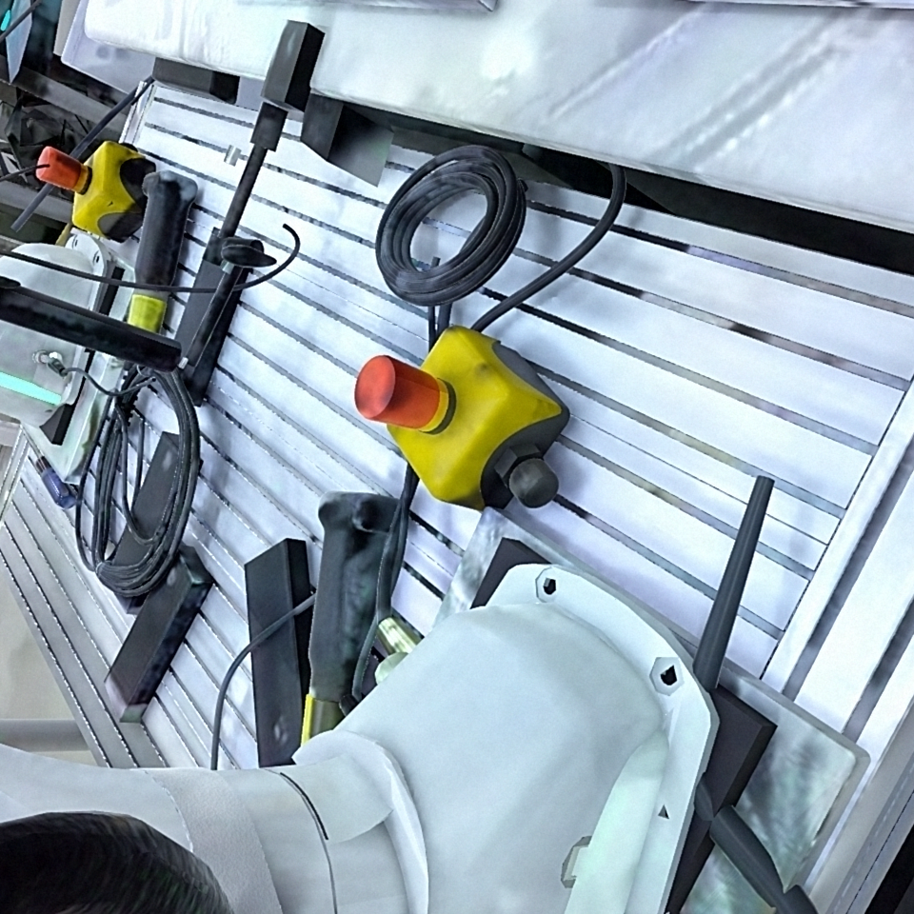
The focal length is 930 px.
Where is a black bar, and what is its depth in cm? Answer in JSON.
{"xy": [149, 643], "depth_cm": 78.0}
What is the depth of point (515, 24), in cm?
51.3
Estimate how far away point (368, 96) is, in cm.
60.6
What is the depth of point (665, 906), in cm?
38.7
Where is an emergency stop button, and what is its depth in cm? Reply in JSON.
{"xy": [488, 439], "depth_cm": 49.4}
